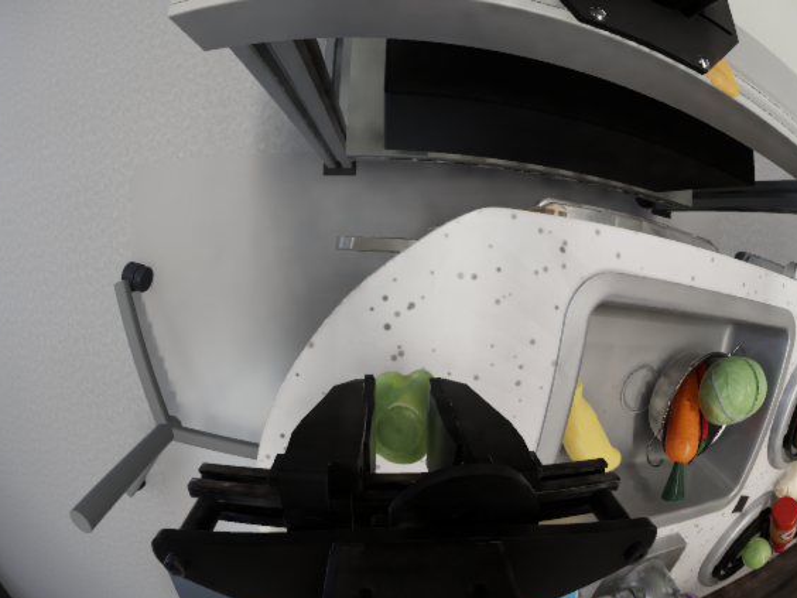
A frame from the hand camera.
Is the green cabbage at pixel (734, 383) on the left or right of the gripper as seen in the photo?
right

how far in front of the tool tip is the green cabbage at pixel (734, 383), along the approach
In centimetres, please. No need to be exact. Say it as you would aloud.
six centimetres

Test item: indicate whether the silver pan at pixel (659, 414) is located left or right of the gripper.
right

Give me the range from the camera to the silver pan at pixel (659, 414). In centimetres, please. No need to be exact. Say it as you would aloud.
twenty-four centimetres

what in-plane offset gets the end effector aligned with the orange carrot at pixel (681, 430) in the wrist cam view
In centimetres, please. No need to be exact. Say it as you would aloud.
right by twenty-two centimetres; down by seven centimetres

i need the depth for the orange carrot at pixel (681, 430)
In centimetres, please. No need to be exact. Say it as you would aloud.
twenty-two centimetres

